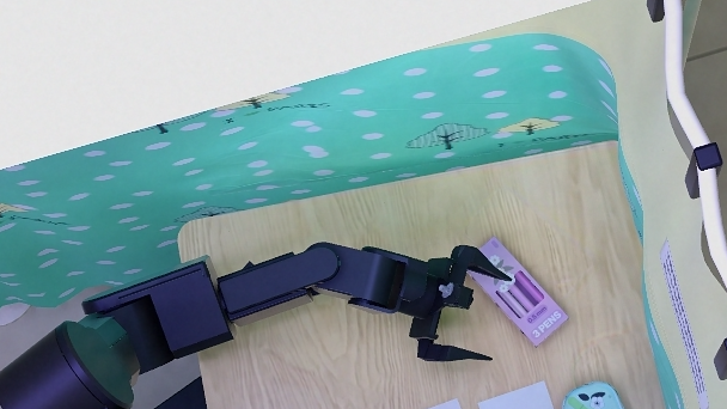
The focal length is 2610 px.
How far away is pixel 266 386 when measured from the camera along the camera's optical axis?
333.9 cm

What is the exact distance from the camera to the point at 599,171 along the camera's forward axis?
3.37 m

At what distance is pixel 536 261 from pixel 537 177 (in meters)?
0.11

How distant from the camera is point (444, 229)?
336.7 cm

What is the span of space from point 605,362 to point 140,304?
0.60 meters

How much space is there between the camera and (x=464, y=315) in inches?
131.63

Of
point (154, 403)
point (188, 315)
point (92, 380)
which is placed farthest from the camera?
point (154, 403)

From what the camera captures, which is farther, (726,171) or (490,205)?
(726,171)

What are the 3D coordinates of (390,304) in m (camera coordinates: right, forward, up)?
(0.033, 3.201, -0.123)

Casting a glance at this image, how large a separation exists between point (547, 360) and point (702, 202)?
105.9 cm

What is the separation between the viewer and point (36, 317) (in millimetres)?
4129

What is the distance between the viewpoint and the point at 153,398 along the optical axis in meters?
4.09

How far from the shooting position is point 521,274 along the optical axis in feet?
10.94

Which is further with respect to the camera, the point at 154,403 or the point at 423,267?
the point at 154,403

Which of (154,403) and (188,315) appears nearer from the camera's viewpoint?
(188,315)

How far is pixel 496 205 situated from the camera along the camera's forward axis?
337.0 centimetres

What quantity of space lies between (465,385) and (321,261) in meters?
0.29

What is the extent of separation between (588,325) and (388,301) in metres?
0.29

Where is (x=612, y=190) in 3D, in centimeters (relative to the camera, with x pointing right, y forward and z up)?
(32.2, 336.5, 1.8)

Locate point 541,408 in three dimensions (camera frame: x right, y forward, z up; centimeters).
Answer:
(22.5, 331.2, -25.9)

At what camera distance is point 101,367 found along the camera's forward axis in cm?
284.2

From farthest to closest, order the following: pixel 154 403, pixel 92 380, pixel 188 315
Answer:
pixel 154 403 → pixel 188 315 → pixel 92 380

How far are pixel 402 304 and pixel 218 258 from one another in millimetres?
302
